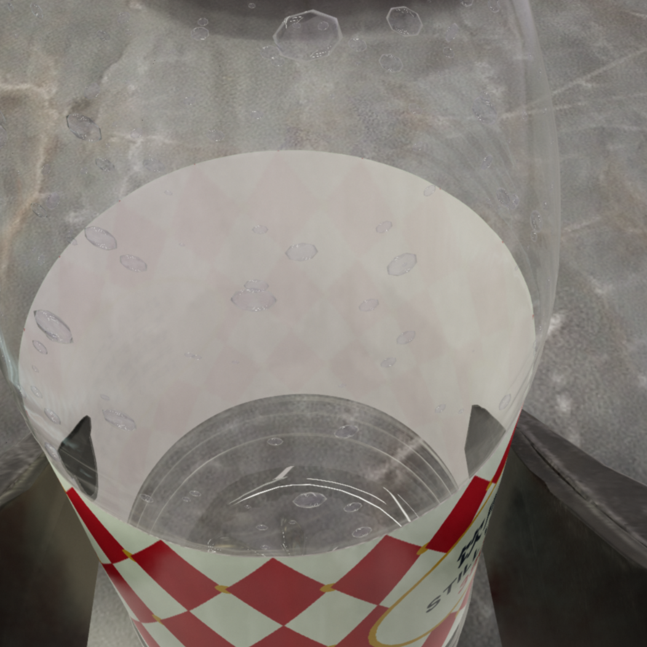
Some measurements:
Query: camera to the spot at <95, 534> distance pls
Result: About 108 mm
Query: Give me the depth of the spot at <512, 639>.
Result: About 127 mm
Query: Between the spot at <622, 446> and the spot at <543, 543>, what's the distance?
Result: About 120 mm
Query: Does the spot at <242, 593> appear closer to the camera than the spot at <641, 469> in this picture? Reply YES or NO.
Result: YES
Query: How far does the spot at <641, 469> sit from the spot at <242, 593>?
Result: About 141 mm
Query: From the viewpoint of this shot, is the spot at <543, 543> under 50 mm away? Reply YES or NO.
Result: NO
